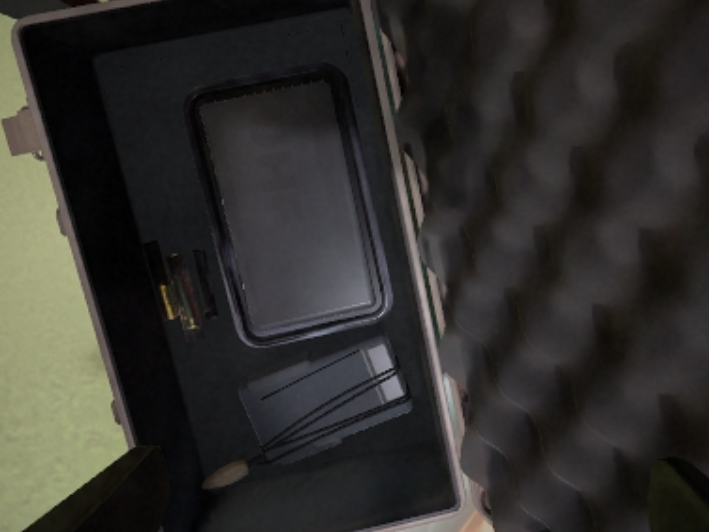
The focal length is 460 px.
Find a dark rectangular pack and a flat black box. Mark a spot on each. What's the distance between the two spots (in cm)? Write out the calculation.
Dark rectangular pack: at (283, 395), depth ≈ 26.0 cm
Flat black box: at (266, 194), depth ≈ 24.3 cm
Offset across the image ≈ 11.3 cm
Depth offset = 26.0 - 24.3 = 1.7 cm
Straight-line distance = √(offset across the image² + depth offset²) = √(11.3² + 1.7²) = 11.4 cm
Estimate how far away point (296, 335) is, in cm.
25.3
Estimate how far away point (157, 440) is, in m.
0.229
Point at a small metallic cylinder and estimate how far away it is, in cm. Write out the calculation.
Pixel: (183, 284)
Opposite edges: (173, 253), (197, 341)
Size in pixels = √((197 - 173)² + (341 - 253)²) = 91 px
Actual size ≈ 5.2 cm
Depth = focal length × actual size / size in pixels = 460 × 5.2 / 91 = 26.3 cm
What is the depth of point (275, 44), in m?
0.254
